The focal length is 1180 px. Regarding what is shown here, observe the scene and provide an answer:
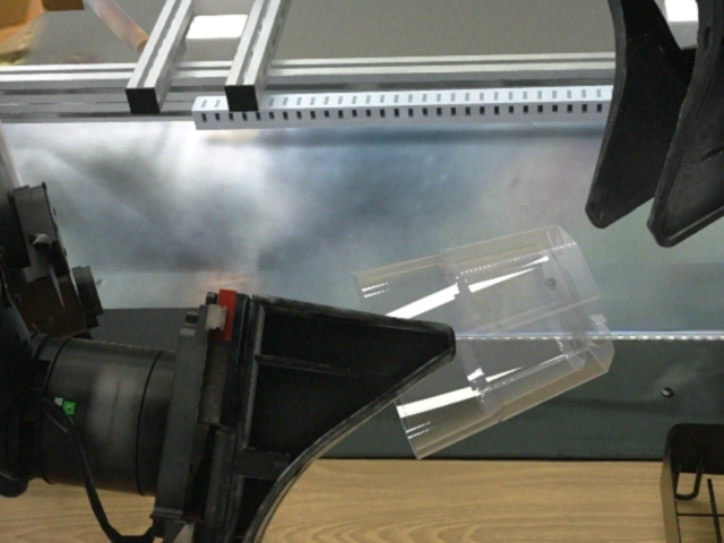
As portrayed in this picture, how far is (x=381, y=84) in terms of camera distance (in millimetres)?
1201

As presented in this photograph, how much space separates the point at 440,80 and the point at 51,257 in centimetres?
73.8

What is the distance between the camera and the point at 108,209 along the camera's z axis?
114.8 centimetres

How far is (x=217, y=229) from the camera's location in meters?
1.11

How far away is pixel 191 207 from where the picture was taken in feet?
3.73

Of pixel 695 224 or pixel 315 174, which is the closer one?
pixel 695 224

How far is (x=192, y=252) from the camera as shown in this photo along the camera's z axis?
1085 mm

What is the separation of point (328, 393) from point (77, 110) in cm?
88.8

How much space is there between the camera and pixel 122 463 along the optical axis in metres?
0.43

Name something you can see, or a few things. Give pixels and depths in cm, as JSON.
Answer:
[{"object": "black wire dish rack", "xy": [689, 456], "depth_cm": 80.0}, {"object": "tall clear cup", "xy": [545, 291], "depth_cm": 47.3}]

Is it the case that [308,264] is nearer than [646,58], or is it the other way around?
[646,58]

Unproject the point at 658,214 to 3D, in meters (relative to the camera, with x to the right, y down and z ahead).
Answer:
(0.116, -0.022, 0.462)

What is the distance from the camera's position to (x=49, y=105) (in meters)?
1.26

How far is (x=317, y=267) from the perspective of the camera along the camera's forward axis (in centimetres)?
105.2

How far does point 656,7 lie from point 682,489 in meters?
0.40

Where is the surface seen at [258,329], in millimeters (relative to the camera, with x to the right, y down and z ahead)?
(-39, 22, 441)

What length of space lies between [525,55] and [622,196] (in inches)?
25.72

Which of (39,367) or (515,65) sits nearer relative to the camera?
(39,367)
